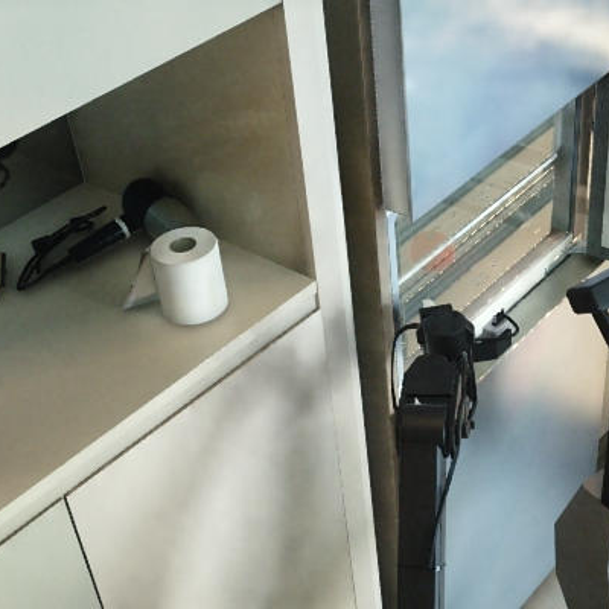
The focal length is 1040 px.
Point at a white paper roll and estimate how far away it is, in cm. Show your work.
Position in the image: (191, 262)
Edge pixels: (170, 321), (193, 227)
Apparent size = sqrt((193 - 170)^2 + (321 - 227)^2) = 97 px
True size ≈ 13.1 cm
Depth = focal length * true size / apparent size = 1040 * 13.1 / 97 = 140.5 cm
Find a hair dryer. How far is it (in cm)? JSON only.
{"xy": [143, 213], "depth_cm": 155.0}
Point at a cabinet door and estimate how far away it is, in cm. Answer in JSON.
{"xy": [258, 500], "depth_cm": 152.6}
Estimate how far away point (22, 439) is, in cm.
127.2
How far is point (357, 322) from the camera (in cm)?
159.6
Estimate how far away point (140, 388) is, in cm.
131.3
